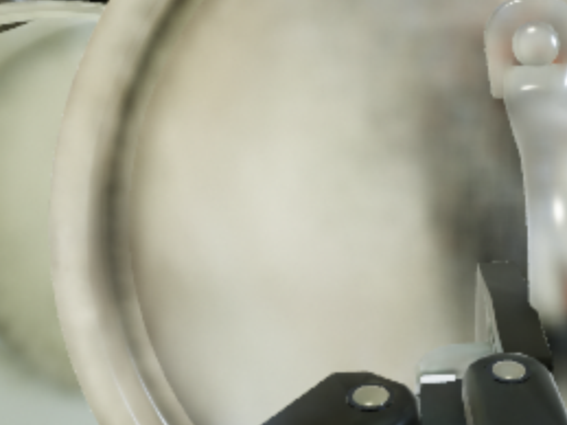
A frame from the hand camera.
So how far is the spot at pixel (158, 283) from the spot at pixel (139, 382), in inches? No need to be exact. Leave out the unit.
1

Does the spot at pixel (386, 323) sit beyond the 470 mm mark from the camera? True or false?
false

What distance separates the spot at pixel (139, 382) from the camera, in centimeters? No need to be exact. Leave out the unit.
22

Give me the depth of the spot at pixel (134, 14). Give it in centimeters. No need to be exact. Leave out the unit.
18

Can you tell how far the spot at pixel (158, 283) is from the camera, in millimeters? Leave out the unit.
208

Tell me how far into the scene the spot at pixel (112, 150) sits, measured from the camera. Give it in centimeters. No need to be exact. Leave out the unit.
20

